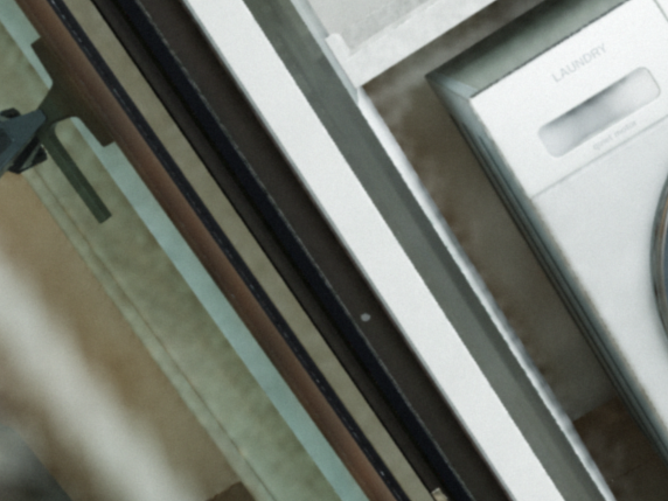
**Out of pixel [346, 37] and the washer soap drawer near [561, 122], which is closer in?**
The washer soap drawer near [561, 122].

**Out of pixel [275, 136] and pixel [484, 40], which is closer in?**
Pixel [275, 136].

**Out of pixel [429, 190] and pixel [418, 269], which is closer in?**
Pixel [418, 269].

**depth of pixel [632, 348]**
Roughly 934 millimeters.

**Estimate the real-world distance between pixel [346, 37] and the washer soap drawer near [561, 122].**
Roughly 761 millimeters.

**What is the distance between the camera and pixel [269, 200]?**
Roughly 897 millimeters.

